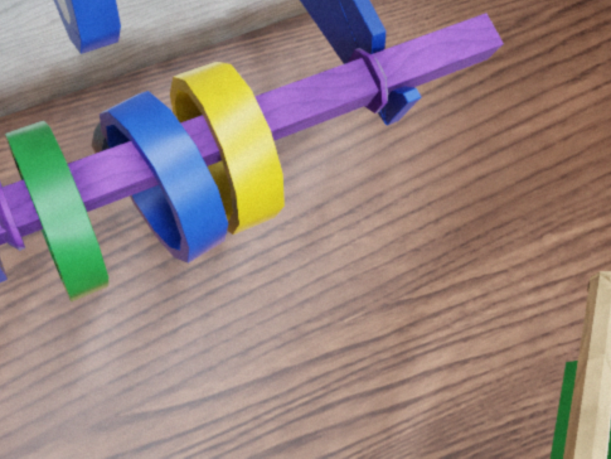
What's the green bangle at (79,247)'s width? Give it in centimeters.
1.4
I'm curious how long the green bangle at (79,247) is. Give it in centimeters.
5.9
